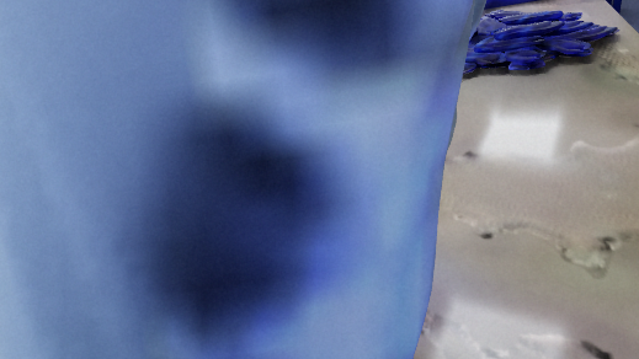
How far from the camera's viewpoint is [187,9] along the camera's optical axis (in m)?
0.030

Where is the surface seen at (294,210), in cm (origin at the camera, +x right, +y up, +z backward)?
(-0.2, -0.3, -3.7)

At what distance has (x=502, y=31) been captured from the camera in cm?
73.8

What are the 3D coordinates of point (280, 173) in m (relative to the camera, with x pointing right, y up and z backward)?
(-0.004, 0.000, -0.035)

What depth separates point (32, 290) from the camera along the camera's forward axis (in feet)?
0.119

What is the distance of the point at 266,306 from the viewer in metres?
0.039

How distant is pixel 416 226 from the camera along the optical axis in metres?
0.045

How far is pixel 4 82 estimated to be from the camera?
0.032 m

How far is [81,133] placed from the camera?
0.030 metres

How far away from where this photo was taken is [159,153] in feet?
0.103

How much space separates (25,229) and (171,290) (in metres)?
0.016

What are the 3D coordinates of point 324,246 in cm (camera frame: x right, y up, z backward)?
(0.0, -0.6, -4.0)

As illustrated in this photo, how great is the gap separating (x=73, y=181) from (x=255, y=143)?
1.5 centimetres

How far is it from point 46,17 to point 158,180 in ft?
0.051

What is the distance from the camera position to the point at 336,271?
0.135 ft

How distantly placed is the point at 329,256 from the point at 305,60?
17mm
